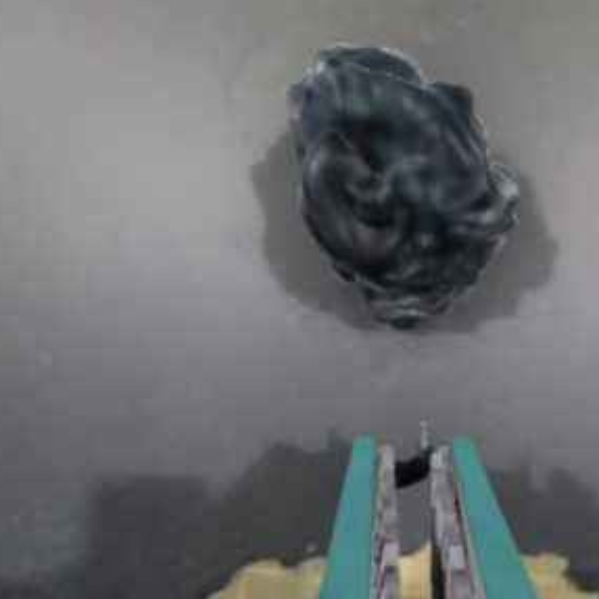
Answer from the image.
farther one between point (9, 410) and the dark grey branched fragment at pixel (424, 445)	point (9, 410)
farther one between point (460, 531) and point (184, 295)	point (184, 295)
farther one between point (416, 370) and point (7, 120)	point (7, 120)
